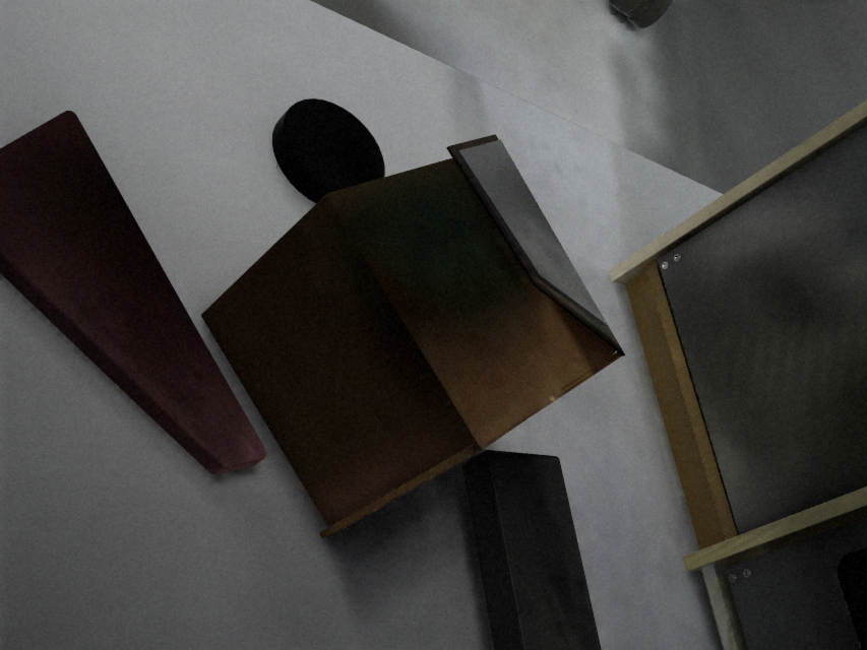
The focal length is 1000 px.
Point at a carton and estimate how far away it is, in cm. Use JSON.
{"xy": [387, 282], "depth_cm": 51.0}
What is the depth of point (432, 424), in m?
0.516
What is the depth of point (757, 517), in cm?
77.1
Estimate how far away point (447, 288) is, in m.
0.540
